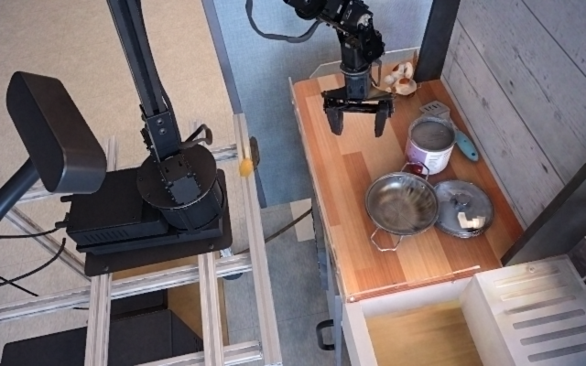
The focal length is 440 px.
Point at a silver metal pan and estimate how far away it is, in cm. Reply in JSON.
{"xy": [419, 201], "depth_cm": 59.4}
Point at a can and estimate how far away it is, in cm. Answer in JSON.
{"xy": [425, 142], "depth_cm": 59.6}
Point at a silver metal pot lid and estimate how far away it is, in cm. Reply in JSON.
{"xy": [476, 212], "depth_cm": 57.0}
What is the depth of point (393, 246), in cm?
56.7
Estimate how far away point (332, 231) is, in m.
0.586
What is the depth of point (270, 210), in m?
1.223
